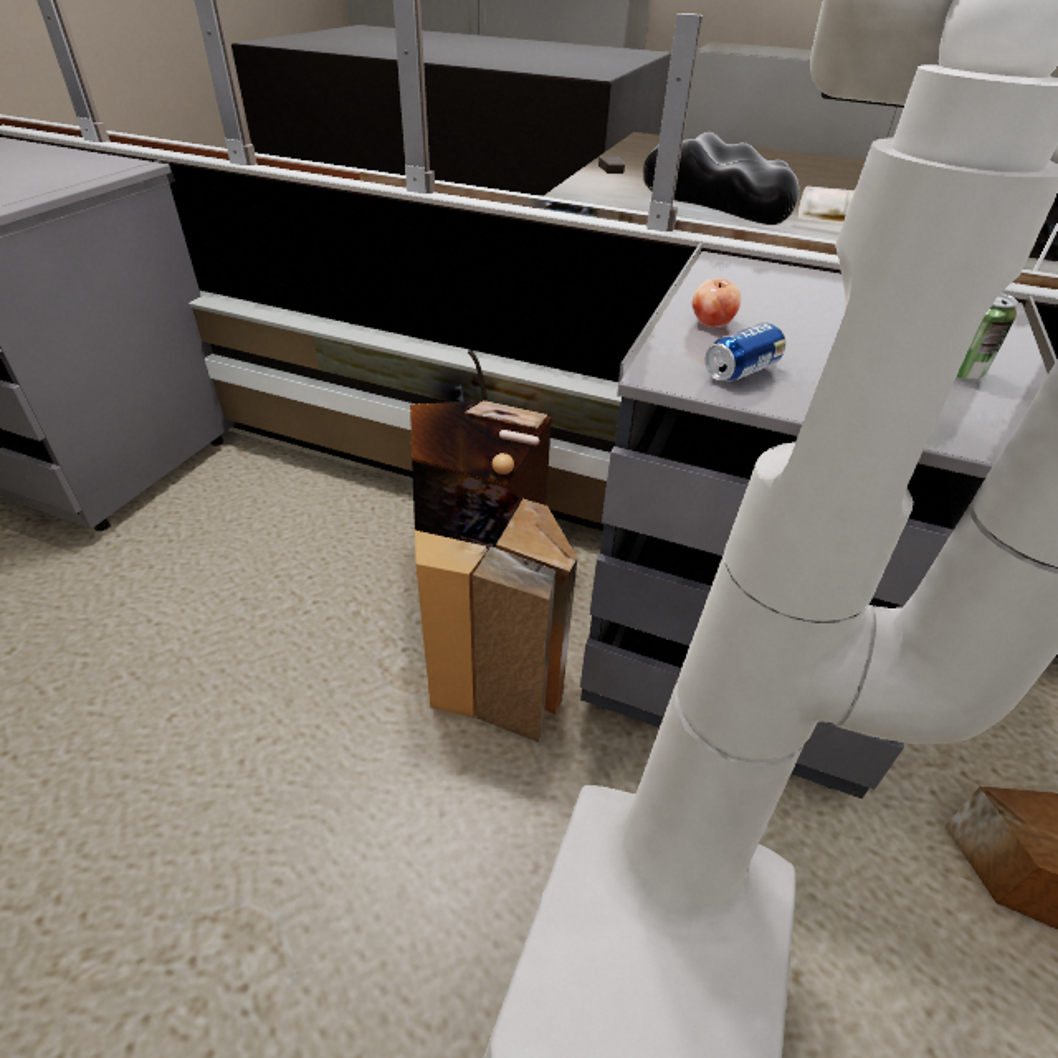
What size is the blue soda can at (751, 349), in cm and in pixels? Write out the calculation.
Physical span ≈ 12.6 cm
Endpoints: (705, 366), (785, 338)
Apparent span = sqrt((785 - 705)^2 + (366 - 338)^2) = 85 px
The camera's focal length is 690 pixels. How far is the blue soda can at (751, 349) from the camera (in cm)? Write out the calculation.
Depth = focal length * physical span / apparent span = 690 * 12.6 / 85 = 102.3 cm
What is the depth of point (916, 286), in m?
0.449
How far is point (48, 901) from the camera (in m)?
1.261
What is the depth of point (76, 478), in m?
1.859
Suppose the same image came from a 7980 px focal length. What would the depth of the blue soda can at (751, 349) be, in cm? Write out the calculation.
Depth = focal length * physical span / apparent span = 7980 * 12.6 / 85 = 1182.9 cm
